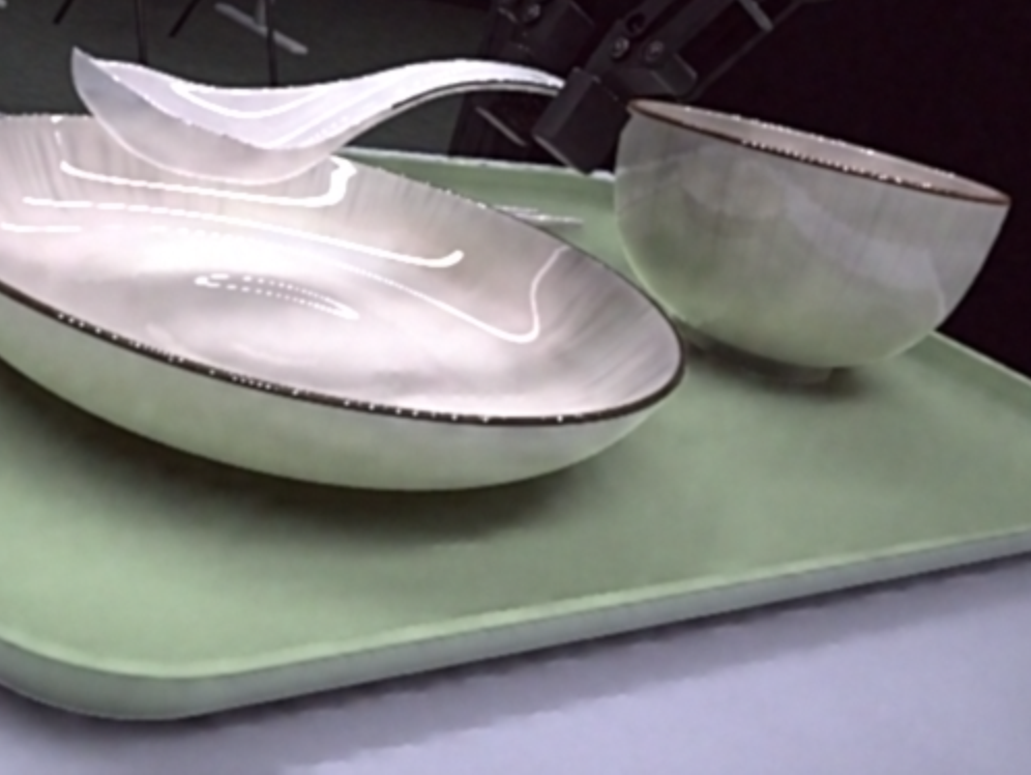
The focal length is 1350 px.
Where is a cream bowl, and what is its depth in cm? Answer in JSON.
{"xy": [742, 276], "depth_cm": 37.6}
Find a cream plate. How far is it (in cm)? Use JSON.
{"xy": [410, 293], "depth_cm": 36.7}
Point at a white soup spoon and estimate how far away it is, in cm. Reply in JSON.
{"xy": [234, 121], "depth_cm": 29.7}
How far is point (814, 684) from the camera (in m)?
0.252
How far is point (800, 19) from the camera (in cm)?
144.0
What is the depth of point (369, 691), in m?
0.215
